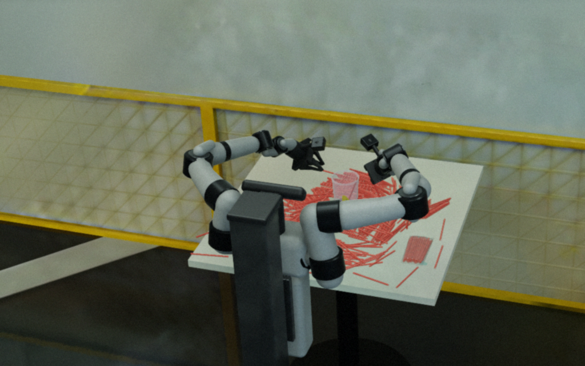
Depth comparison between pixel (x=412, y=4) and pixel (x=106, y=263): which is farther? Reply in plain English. Of pixel (x=412, y=4) and pixel (x=106, y=263), the more remote from the camera is pixel (x=106, y=263).
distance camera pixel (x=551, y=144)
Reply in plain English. Pixel (x=551, y=144) is at a depth of 3.99 meters.
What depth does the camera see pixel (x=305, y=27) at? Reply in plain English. Pixel (x=305, y=27) is at a depth of 4.12 meters.
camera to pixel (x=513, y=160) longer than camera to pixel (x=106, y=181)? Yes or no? No.
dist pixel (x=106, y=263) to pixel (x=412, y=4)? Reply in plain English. The direct distance between pixel (x=106, y=263) and pixel (x=412, y=4) works out to 1.82 meters.
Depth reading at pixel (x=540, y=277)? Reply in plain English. The scene depth at pixel (x=540, y=277) is 4.34 meters.
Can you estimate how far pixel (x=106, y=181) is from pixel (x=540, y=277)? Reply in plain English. A string stretched from pixel (x=540, y=277) to pixel (x=106, y=181) would measure 1.93 meters.
